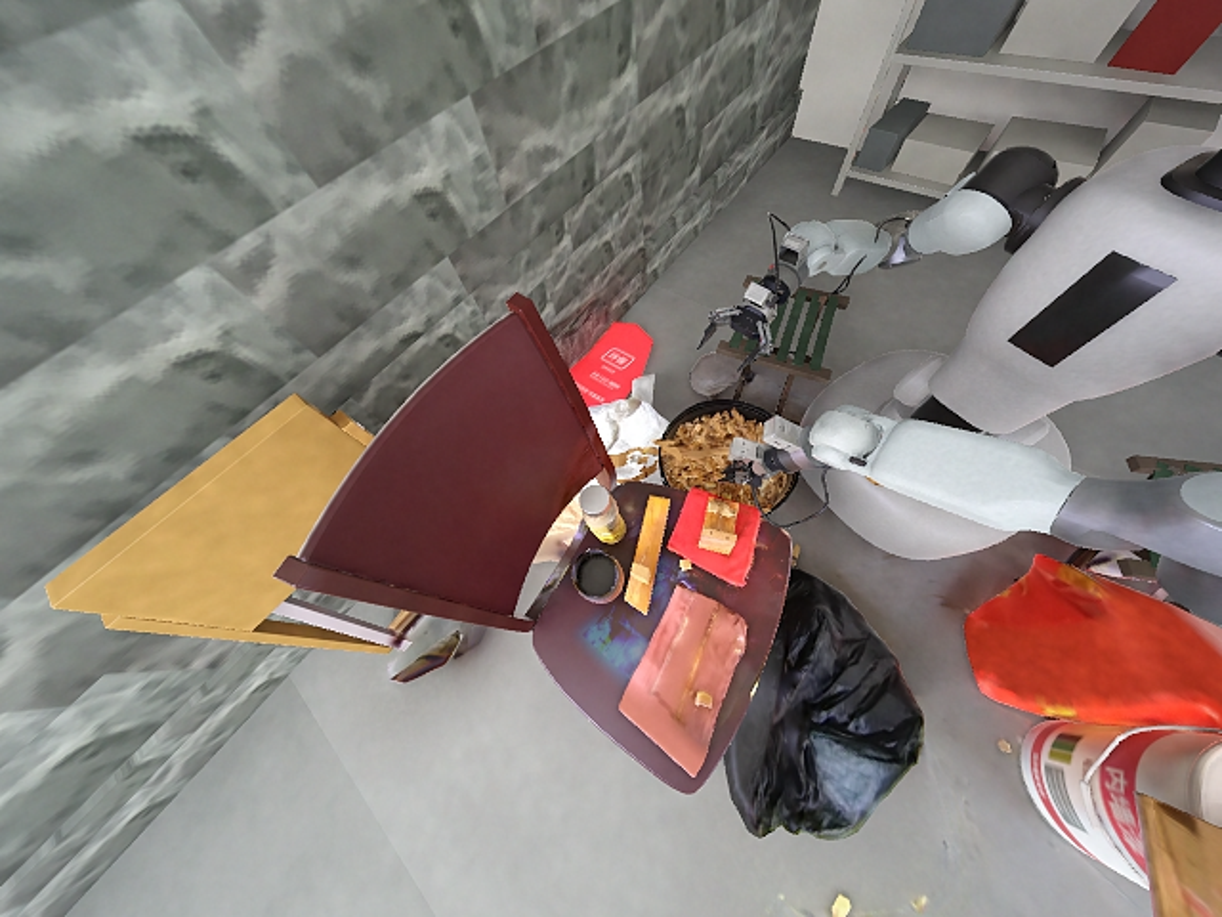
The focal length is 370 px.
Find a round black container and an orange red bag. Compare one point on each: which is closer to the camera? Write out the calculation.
Round black container: pixel (680, 426), depth: about 97.0 cm
Orange red bag: pixel (1119, 667), depth: about 76.2 cm
Depths: 76.2 < 97.0
Closer: orange red bag
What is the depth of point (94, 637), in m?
0.716
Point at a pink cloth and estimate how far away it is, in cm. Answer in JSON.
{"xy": [671, 673], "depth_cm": 64.9}
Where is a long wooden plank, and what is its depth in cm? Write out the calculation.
Location: (638, 600)
Edge pixels: (635, 607), (661, 497)
Apparent span = sqrt((661 - 635)^2 + (607 - 497)^2) = 113 px
Real span: about 22.6 cm
Depth = focal length * real span / apparent span = 370 * 22.6 / 113 = 74.0 cm
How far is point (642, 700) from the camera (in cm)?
63.5
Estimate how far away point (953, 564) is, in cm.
105.8
